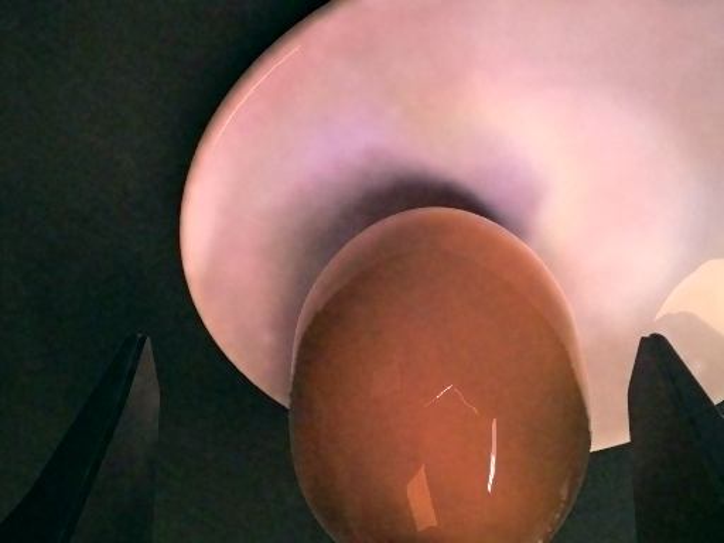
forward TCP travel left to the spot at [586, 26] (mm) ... 12
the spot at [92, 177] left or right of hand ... left
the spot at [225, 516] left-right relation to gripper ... left
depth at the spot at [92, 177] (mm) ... 128
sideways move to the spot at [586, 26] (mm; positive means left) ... -23
